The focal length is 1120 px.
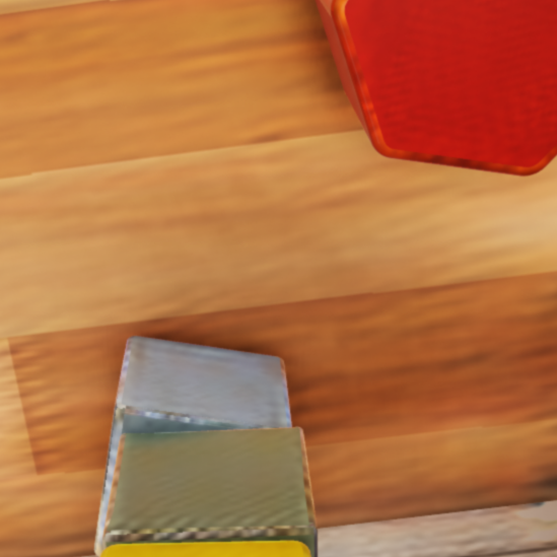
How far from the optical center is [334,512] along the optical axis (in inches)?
8.79

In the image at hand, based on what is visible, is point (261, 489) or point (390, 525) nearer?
point (261, 489)

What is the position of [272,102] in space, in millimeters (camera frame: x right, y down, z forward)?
(-1, -30, 193)

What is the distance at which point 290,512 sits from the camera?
0.517 feet

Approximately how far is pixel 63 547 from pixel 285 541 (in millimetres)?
85

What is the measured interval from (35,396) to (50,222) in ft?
0.115

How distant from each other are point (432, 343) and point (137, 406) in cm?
6.0

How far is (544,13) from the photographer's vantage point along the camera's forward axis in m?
0.149

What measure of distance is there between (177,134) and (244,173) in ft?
0.045

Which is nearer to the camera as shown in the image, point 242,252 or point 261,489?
point 261,489

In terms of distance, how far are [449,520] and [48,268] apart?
0.092 meters

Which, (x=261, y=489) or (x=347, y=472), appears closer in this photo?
(x=261, y=489)

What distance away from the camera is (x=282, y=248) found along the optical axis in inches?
7.99

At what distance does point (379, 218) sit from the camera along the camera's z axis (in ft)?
0.662

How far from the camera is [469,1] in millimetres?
148

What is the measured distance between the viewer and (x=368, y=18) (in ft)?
0.486

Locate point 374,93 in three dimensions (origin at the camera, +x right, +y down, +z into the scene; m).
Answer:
(0.013, -0.025, 0.152)

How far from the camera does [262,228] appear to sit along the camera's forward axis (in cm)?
20.1

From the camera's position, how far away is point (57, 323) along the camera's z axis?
0.206 metres

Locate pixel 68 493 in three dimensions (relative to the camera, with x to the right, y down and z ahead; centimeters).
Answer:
(-4.1, 4.2, 21.9)

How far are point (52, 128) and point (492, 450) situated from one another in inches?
4.10
